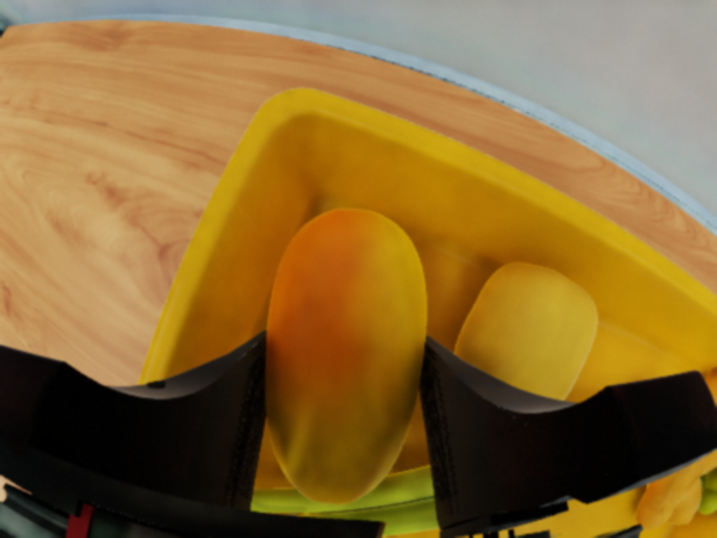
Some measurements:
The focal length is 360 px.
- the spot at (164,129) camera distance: 190 mm
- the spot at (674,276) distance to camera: 114 mm
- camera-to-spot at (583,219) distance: 116 mm
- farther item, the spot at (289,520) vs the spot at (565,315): The spot at (565,315)
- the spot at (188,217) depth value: 183 mm
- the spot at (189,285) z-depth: 114 mm
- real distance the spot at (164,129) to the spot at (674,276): 284 mm
